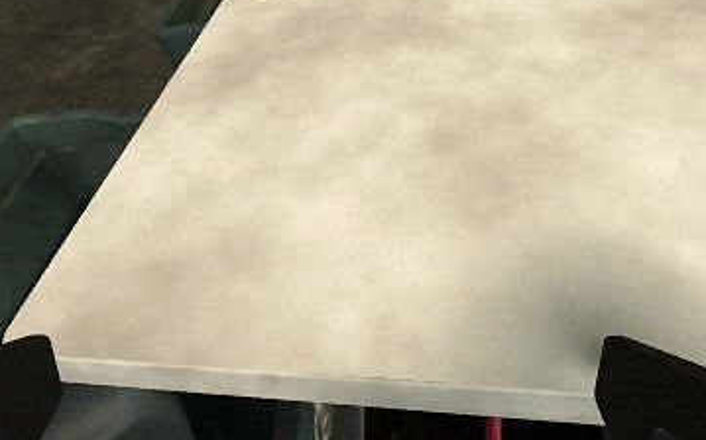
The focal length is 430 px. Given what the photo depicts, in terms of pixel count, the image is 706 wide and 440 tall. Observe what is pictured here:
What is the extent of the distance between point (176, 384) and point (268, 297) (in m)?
0.06

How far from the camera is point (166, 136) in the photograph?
277mm

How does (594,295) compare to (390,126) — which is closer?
(594,295)

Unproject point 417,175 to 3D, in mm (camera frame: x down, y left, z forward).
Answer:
(-24, -34, 223)

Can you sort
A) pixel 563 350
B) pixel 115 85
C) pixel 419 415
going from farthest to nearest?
pixel 115 85
pixel 419 415
pixel 563 350

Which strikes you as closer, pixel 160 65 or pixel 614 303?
pixel 614 303

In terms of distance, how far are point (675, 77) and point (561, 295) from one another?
16.2cm

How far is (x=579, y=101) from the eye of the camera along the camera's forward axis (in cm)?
23.7

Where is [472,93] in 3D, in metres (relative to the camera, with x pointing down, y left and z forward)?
(-0.078, -0.073, 0.255)

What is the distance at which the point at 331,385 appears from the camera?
177 mm

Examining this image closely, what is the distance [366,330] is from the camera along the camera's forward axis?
0.589 ft

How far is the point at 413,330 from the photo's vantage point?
0.18 meters

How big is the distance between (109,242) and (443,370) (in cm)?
17.8

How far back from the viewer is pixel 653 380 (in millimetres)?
66

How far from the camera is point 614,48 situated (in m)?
0.26

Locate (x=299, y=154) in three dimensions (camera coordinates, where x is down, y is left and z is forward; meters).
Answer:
(-0.039, 0.031, 0.247)

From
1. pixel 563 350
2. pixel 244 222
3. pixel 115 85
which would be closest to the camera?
pixel 563 350

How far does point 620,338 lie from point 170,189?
230mm

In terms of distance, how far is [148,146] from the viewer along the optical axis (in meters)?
0.27

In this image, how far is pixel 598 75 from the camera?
247mm

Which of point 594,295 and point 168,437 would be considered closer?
point 594,295

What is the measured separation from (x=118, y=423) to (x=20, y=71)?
166.7 cm

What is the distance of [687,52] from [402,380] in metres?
0.26
